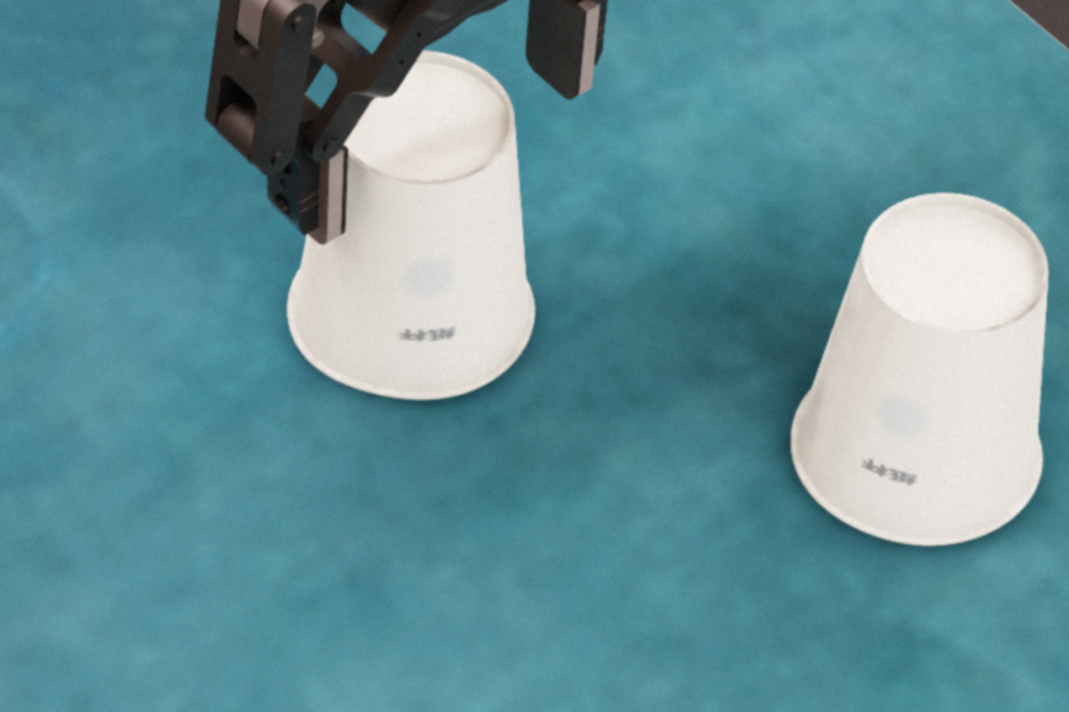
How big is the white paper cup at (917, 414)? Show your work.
Real size: about 10.2 cm
Edges: (913, 544), (924, 195)
Apparent size = sqrt((924 - 913)^2 + (544 - 195)^2) = 349 px
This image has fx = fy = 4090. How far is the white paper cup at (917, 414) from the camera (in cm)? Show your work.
Depth = focal length * real size / apparent size = 4090 * 10.2 / 349 = 119.5 cm
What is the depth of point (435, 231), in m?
1.151
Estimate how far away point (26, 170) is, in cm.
124.3
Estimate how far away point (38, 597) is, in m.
1.140
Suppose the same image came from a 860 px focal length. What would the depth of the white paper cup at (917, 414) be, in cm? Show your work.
Depth = focal length * real size / apparent size = 860 * 10.2 / 349 = 25.1 cm
